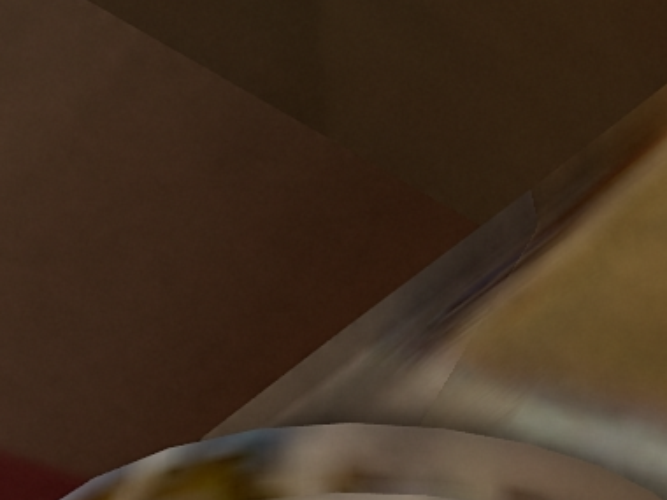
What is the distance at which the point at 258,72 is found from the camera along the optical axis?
0.821 ft

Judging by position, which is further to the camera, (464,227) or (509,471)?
(464,227)

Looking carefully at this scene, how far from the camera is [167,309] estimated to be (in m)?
0.269

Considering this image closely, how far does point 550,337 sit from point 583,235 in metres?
0.013

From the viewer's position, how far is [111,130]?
9.68 inches

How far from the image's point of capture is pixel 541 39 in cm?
34.6

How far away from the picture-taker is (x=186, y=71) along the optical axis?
9.46 inches

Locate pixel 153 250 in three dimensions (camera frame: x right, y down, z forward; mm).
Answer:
(-31, 0, 261)

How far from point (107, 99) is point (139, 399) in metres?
0.065

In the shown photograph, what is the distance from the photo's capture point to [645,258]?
0.150 meters

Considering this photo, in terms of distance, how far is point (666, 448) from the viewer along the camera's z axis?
166mm

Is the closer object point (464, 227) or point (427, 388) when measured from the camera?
point (427, 388)

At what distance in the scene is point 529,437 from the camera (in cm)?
16.5

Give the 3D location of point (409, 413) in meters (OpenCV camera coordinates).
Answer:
(0.008, 0.017, 0.162)

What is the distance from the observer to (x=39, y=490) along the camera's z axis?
295mm

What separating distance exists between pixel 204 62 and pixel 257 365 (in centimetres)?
6.3

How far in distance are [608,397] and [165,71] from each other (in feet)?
0.346

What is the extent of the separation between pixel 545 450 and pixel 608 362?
13 mm

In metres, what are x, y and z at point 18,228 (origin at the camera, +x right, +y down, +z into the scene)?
(-0.053, -0.004, 0.256)
